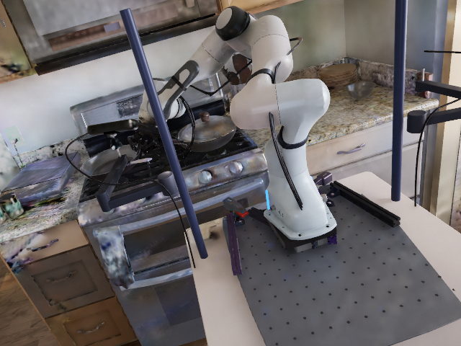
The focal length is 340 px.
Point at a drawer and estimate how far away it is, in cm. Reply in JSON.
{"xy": [15, 251], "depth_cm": 135.6}
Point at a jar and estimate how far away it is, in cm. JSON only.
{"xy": [11, 207], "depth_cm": 137.1}
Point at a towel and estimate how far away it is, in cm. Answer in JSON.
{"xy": [110, 250], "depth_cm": 129.2}
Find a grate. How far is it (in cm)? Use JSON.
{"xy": [248, 143], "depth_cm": 141.8}
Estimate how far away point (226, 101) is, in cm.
189.2
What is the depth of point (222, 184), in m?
1.324
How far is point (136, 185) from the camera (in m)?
1.343
